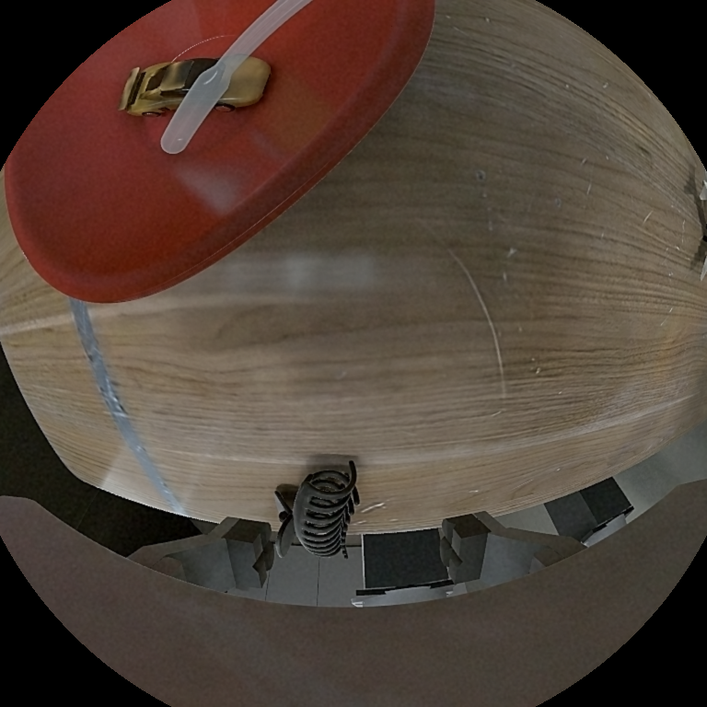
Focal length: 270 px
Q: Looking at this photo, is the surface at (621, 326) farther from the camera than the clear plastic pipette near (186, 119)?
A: yes
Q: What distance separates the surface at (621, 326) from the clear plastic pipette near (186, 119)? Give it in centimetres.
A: Straight line: 25.8cm.
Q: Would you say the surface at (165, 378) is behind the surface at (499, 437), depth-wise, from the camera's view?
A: no
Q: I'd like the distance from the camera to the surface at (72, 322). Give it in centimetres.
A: Estimated at 11.4cm.
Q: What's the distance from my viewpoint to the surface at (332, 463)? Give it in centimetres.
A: About 16.4cm.
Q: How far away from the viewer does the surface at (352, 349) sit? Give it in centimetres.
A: 12.7cm.
